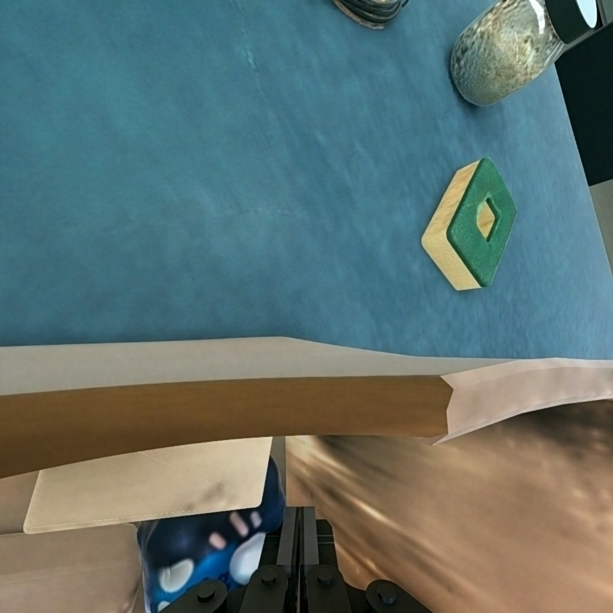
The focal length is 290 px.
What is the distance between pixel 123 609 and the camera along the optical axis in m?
0.102

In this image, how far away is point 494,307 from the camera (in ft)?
1.048

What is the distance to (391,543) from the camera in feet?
0.353

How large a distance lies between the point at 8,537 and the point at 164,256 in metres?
0.124

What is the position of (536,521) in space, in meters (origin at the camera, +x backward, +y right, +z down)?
(-0.074, 0.058, 0.054)

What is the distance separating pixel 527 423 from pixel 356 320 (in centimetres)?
14.3

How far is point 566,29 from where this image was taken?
0.801 ft

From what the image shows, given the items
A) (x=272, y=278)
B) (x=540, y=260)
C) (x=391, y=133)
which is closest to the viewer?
(x=272, y=278)

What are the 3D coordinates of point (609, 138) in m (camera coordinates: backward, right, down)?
(-0.927, 0.955, -0.530)

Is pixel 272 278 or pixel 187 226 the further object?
pixel 272 278

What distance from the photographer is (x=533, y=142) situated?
0.404m

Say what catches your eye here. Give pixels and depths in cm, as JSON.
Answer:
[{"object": "clear jar", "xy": [490, 52], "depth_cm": 26.5}, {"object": "green rectangular block", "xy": [467, 214], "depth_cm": 25.1}]

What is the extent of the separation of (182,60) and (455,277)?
0.258m

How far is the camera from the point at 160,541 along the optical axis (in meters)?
0.105

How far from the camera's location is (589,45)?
0.858 m

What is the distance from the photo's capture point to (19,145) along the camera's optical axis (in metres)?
0.126

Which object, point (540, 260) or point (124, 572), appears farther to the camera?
point (540, 260)

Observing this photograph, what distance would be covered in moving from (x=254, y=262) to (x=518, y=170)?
38.8 centimetres
